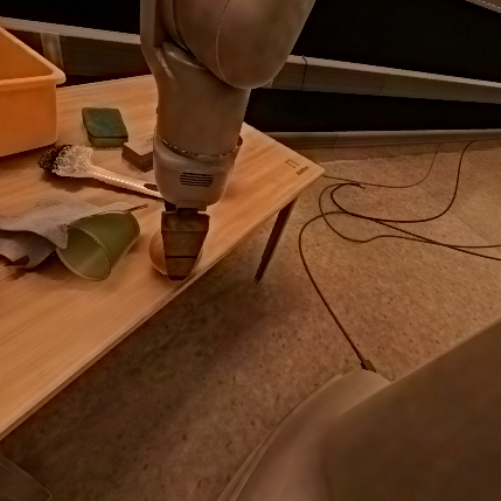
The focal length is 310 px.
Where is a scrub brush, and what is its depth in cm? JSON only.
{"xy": [76, 162], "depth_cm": 48.8}
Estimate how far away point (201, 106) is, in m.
0.249
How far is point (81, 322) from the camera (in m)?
0.356
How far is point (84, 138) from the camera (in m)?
0.608
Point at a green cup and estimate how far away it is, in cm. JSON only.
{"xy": [81, 256], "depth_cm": 40.9}
